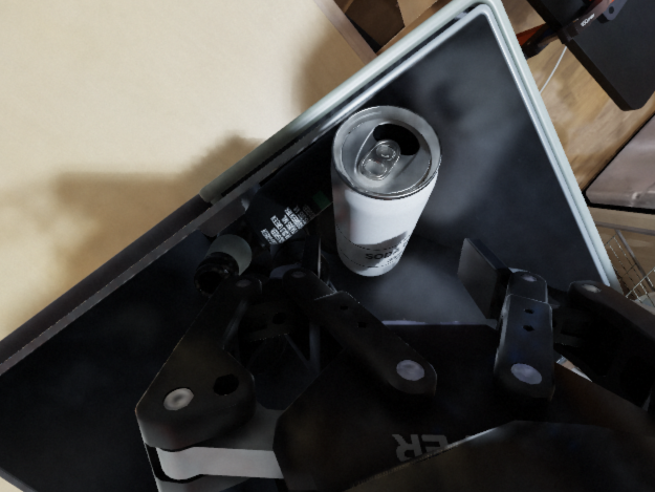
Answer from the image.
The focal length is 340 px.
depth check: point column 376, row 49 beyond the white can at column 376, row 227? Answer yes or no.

yes

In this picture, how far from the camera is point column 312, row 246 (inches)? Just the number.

5.8

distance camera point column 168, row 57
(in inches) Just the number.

15.5

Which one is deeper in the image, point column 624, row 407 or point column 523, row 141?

point column 523, row 141

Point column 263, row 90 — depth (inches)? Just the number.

16.6

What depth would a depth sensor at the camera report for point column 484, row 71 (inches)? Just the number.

4.7

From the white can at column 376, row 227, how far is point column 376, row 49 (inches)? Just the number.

44.0

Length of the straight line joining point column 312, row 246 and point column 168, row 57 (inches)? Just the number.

14.8

